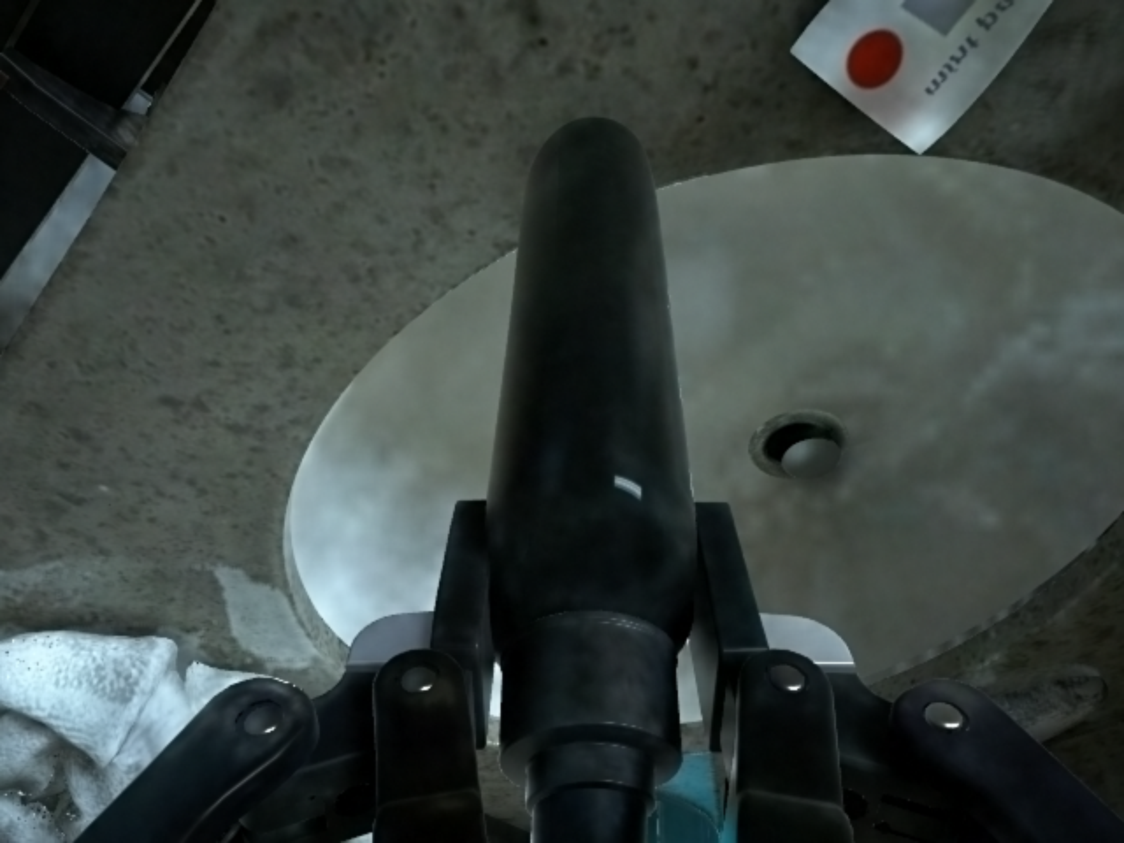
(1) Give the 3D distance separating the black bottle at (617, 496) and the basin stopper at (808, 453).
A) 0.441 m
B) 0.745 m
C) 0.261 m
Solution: A)
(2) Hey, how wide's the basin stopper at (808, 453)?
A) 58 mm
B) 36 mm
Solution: B)
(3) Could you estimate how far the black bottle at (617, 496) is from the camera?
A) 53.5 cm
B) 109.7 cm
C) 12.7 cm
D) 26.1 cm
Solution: C)
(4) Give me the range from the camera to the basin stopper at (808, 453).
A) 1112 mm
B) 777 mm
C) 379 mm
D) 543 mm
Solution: D)
